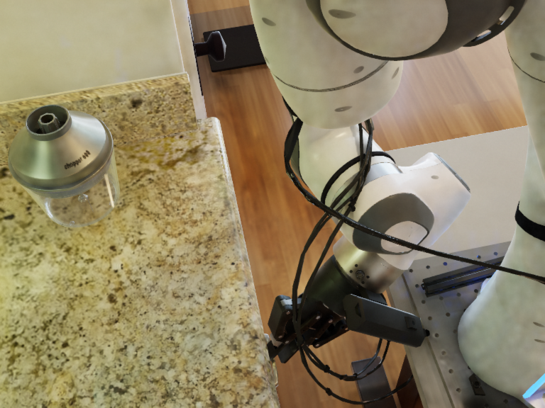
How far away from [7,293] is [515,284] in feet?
2.080

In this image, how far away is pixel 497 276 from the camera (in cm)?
70.8

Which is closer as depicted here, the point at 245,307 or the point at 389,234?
the point at 389,234

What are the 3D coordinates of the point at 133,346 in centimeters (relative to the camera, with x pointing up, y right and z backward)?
(-17.8, -17.3, -78.2)

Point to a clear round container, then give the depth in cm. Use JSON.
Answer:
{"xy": [74, 212], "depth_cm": 84.7}

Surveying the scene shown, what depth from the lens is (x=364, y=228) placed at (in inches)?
20.66

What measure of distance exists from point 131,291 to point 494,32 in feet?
1.993

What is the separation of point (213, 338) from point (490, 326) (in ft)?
1.097

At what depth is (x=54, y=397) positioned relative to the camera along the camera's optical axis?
746 millimetres

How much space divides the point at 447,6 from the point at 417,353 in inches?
23.94

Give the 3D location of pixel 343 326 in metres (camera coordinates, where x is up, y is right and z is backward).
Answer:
(-0.170, 0.098, -0.871)

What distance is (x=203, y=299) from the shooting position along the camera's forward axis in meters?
0.818

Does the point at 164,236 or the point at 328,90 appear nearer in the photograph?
the point at 328,90

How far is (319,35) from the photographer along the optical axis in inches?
17.07

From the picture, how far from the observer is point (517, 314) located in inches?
26.63

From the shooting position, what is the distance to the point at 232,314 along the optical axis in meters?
0.804

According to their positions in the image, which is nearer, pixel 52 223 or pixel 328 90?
pixel 328 90

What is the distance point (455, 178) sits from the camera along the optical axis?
720mm
